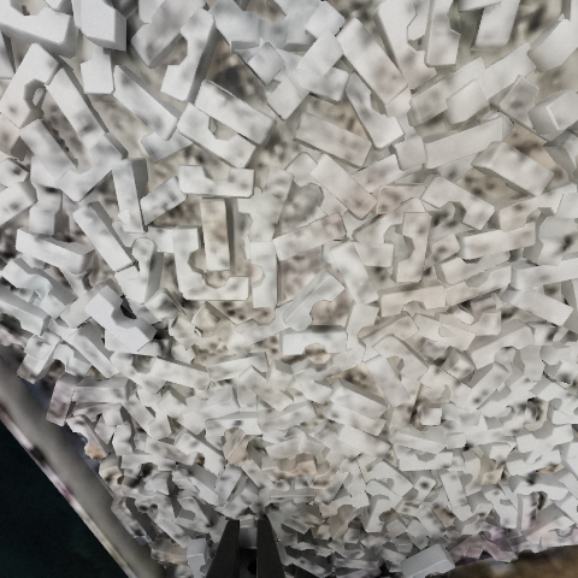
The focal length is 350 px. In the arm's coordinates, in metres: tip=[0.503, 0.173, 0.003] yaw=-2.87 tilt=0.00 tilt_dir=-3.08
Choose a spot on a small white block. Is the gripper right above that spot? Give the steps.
Small white block: at (99, 12)
Going straight down, the gripper lands at: (250, 479)
Gap right in the image ≈ -0.026 m
Gap up in the image ≈ 0.126 m
Image right, in the arm's axes = (cos(yaw), sin(yaw)) = (cos(-2.87), sin(-2.87)) = (-0.963, -0.268)
Image up, in the arm's axes = (-sin(yaw), cos(yaw)) = (0.268, -0.963)
Move = gap right × image right + gap up × image up = -0.026 × (-0.963, -0.268) + 0.126 × (0.268, -0.963) = (0.059, -0.114) m
New position = tip + move = (0.503, 0.173) + (0.059, -0.114) = (0.562, 0.059) m
Length of the move = √(0.059² + (-0.114)²) = 0.128 m
Lined up (within 0.02 m)? 0.128 ≥ 0.02, so no
